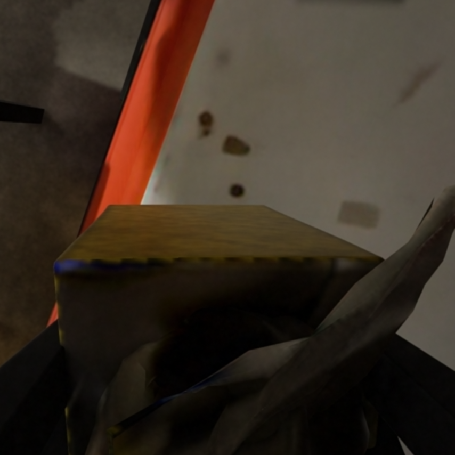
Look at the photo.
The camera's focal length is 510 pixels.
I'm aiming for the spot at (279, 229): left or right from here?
right
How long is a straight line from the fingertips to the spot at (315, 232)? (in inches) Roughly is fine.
1
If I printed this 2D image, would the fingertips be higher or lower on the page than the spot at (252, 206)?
lower
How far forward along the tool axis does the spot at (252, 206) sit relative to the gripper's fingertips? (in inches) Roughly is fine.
2
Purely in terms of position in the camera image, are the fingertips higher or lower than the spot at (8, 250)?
lower
